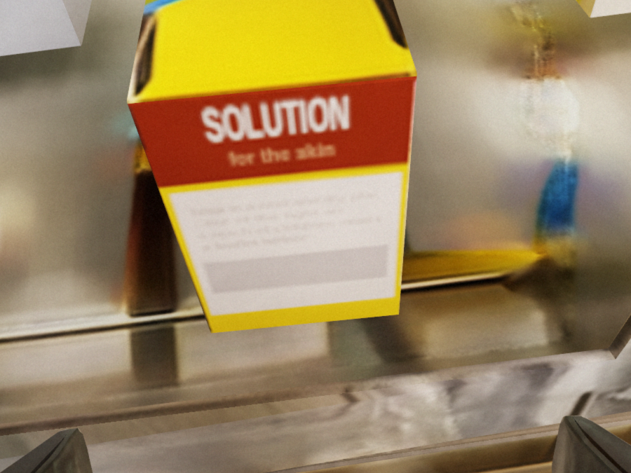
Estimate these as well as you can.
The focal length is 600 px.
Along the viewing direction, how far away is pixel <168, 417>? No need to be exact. Around 6 in.
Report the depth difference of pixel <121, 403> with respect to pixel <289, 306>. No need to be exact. 2 in farther.
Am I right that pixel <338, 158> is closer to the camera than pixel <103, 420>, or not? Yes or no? Yes
